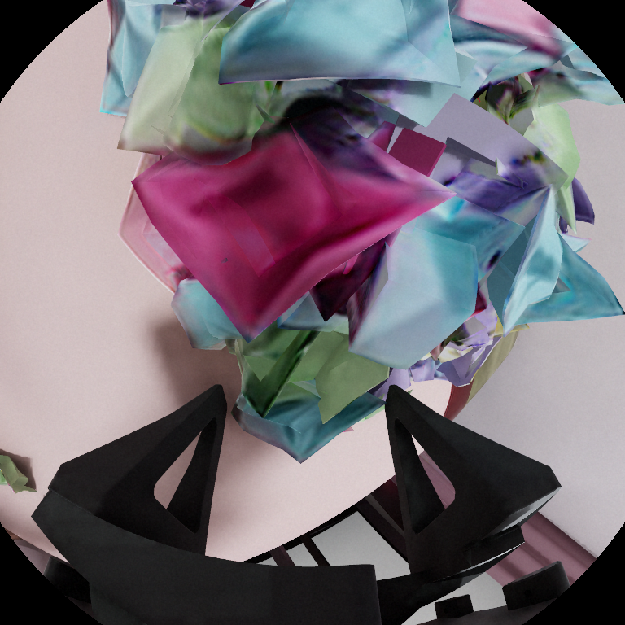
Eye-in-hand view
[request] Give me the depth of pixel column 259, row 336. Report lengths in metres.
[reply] about 0.10 m
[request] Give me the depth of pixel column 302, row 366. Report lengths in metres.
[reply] about 0.10 m
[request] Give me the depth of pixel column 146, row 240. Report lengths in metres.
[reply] about 0.07 m
